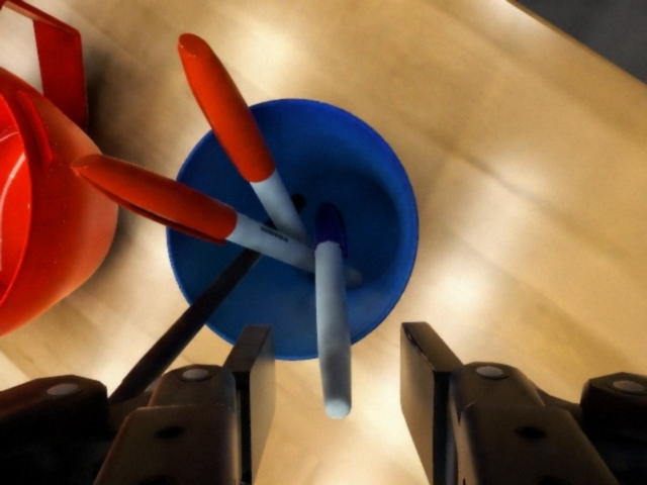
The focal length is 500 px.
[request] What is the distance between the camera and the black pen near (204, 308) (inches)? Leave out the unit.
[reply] 6.1
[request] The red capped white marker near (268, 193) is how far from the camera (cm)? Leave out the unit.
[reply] 17.5
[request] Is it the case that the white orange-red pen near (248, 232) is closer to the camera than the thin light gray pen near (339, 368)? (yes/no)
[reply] no
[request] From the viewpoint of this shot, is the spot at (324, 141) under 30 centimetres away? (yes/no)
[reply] yes
